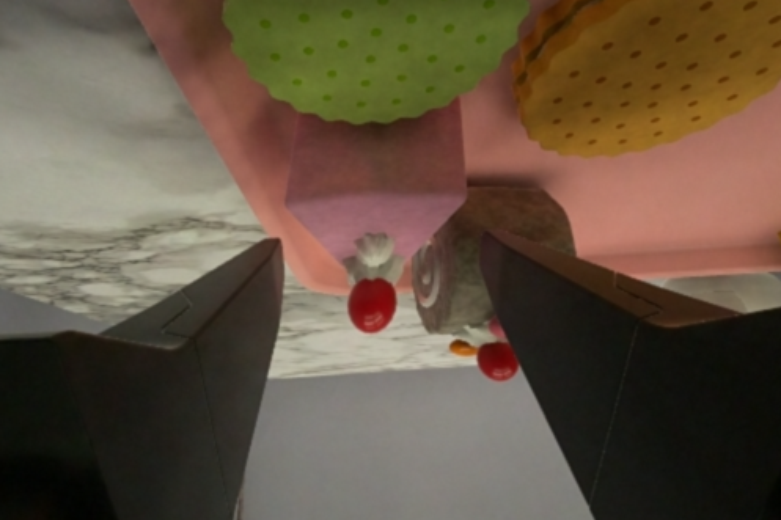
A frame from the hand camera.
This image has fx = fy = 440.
My camera shows the point at (x=607, y=175); should I move up or down in this frame to point straight at it? Reply in plain English.
=> Up, in the image.
What is the lateral distance, with direction, from the gripper tips to the point at (x=607, y=175)? Reply in plain English.
=> Best guess: 7.2 cm to the right.
What horizontal-and-vertical displacement aligns the gripper with the point at (x=58, y=85)? Reply in plain English.
=> 7.3 cm to the left and 4.1 cm up in the gripper frame.
L/R offset to the point at (x=434, y=347) from the tips? Reply in plain English.
=> Close to 7.5 cm to the right.
How much should the hand move up or down, in its own frame, to line up with the point at (x=434, y=347)? Reply in plain English.
=> I'd say 21.7 cm down.
find the forward offset of the point at (x=58, y=85) from the fingertips along the approach axis
Reply in plain English.
=> Still 0.6 cm.
